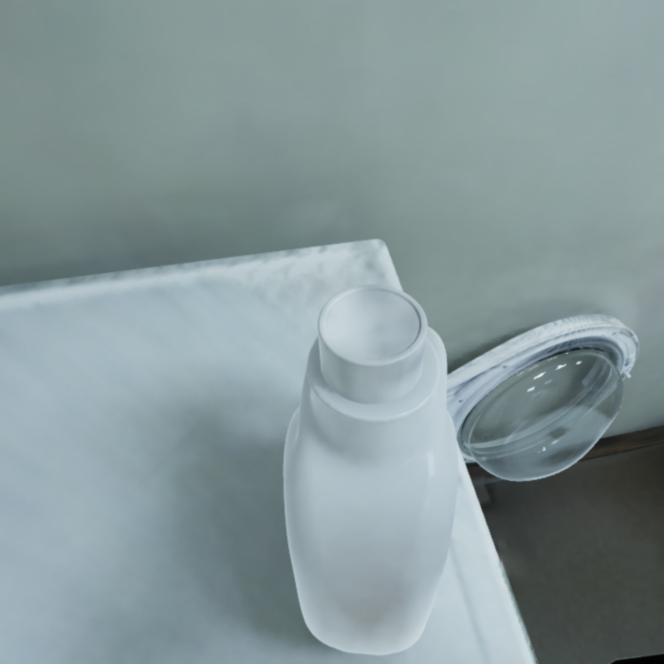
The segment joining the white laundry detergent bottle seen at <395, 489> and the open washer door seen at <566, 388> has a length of 90.5 cm.
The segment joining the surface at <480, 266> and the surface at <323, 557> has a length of 80.4 cm.
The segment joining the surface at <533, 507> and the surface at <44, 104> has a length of 162.1 cm.
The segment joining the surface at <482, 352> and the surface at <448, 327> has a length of 14.3 cm.
